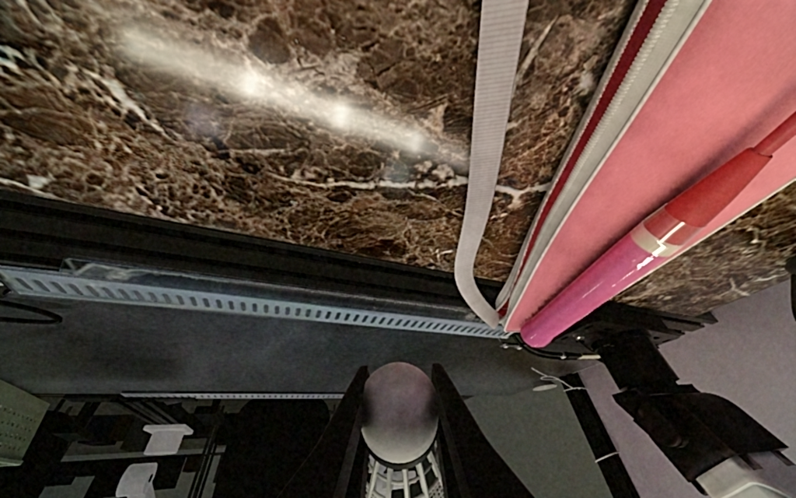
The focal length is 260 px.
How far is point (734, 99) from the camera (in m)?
0.113
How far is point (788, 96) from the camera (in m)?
0.116
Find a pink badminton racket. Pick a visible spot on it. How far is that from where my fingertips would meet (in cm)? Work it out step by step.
Where the fingertips would meet: at (400, 378), depth ≈ 9.6 cm
Pink badminton racket: at (591, 294), depth ≈ 19.9 cm
Forward = object depth - fingertip depth = 19.9 - 9.6 = 10.3 cm
Right of the fingertips ≈ 15.0 cm
Down from the fingertips ≈ -1.3 cm
Distance = √(forward² + right² + down²) = √(10.3² + 15.0² + (-1.3)²) = 18.2 cm
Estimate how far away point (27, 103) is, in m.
0.123
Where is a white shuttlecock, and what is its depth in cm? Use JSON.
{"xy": [412, 434], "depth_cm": 7.1}
